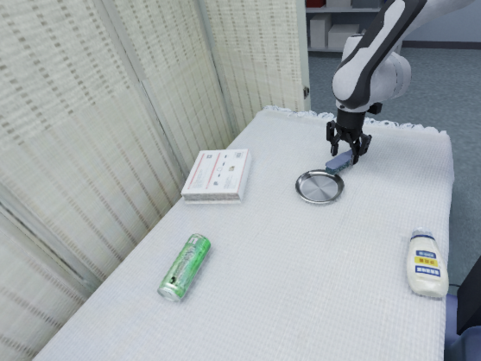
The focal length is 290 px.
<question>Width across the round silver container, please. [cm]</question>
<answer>To fit around the round silver container, the fingers should spread 14.1 centimeters.</answer>
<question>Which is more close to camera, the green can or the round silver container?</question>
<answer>For the green can versus the round silver container, closer to the camera is the green can.</answer>
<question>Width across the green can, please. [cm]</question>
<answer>To grasp the green can, the gripper must open about 5.5 centimeters.</answer>
